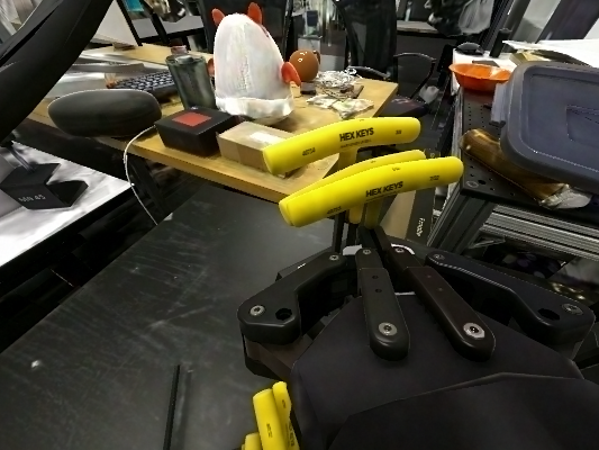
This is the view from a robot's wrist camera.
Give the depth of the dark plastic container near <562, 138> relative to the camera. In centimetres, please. It's about 29.2 centimetres away.
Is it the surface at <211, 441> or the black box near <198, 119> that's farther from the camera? That would be the black box near <198, 119>.
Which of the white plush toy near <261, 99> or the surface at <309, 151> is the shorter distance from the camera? The surface at <309, 151>.
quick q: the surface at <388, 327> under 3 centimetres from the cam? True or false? false
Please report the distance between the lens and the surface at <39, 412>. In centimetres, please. Depth: 24.1 centimetres.
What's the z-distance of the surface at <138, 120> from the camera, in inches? 21.7 inches, roughly.
